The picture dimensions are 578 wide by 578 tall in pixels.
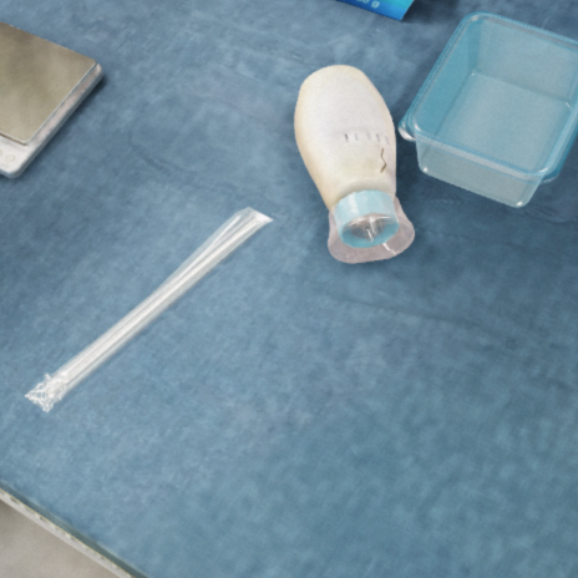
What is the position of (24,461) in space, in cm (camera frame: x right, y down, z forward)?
(-16.9, 11.0, 71.7)

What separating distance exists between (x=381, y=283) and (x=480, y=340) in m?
0.079

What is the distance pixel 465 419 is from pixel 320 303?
0.127 metres

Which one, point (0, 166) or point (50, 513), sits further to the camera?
point (0, 166)

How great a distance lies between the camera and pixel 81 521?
696 millimetres

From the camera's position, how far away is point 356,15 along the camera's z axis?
3.027 feet

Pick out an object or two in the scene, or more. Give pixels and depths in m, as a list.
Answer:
- clear wrapped straw [50, 394]: 0.731 m
- cream bottle [330, 151]: 0.792 m
- kitchen scale [4, 130]: 0.839 m

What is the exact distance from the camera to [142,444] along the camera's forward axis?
0.722 meters

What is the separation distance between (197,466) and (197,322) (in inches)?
4.15

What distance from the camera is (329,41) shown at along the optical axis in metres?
0.907

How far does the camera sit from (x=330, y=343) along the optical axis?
0.760 metres

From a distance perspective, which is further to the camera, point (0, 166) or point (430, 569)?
point (0, 166)

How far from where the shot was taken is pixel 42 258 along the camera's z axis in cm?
79.9

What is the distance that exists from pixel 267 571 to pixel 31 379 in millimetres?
204

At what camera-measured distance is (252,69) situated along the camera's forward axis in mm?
893

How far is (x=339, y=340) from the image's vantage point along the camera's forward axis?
76.0cm

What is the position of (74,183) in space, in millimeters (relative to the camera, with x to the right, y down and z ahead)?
(-161, -79, 834)

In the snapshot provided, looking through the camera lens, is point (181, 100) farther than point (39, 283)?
Yes
